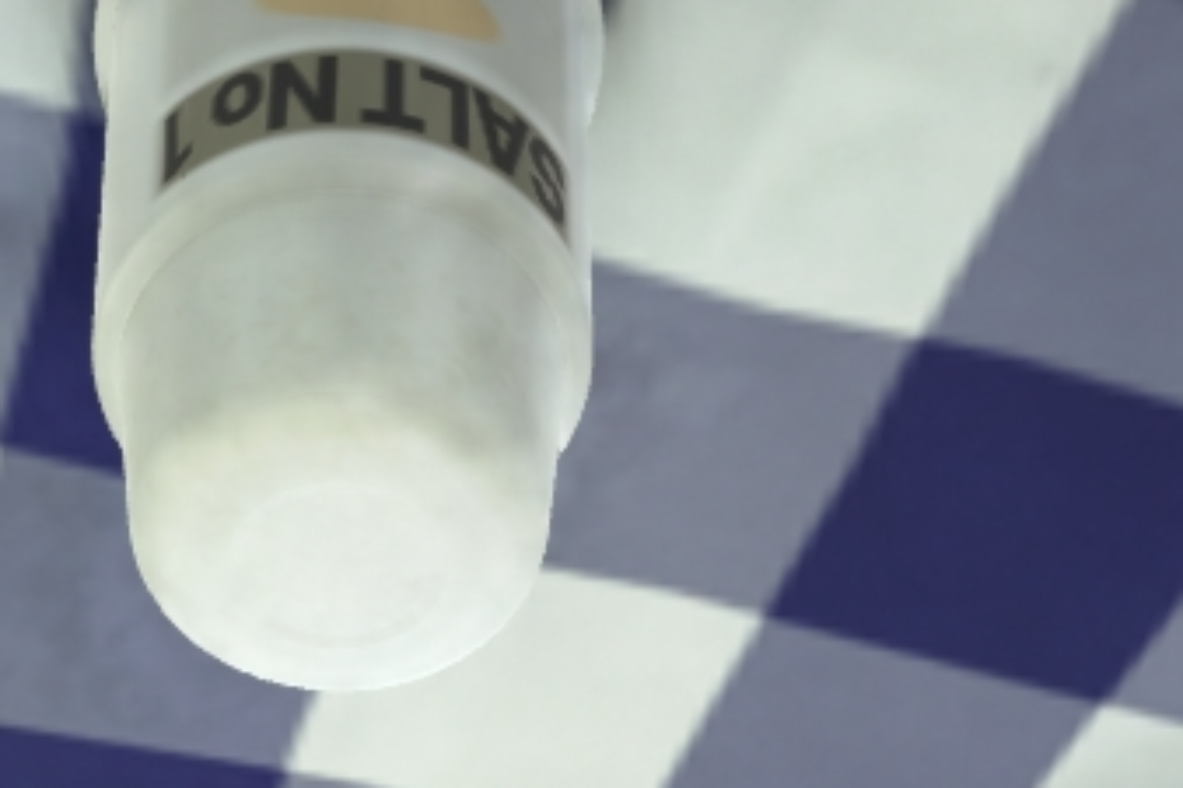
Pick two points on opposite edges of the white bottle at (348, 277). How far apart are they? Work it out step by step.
True size ≈ 3.5 cm
Endpoints: (98, 274), (591, 280)
Size in the image = √((591 − 98)² + (280 − 274)²) = 493 px
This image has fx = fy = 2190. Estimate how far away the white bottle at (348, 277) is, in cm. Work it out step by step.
Depth = focal length × true size ÷ size in the image = 2190 × 3.5 ÷ 493 = 15.5 cm
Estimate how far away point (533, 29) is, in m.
0.17
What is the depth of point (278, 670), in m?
0.15
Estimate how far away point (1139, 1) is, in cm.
19.3
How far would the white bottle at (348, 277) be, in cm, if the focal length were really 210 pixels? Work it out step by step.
Depth = focal length × true size ÷ size in the image = 210 × 3.5 ÷ 493 = 1.5 cm
